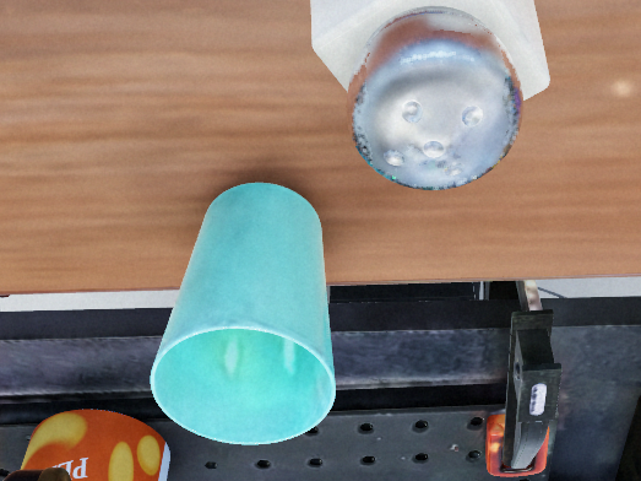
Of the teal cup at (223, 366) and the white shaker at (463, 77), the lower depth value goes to the white shaker.
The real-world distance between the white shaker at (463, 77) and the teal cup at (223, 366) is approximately 167 mm.
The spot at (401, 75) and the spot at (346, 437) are 318 mm apart.
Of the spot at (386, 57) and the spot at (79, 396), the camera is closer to the spot at (386, 57).
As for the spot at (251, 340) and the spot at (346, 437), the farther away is the spot at (346, 437).
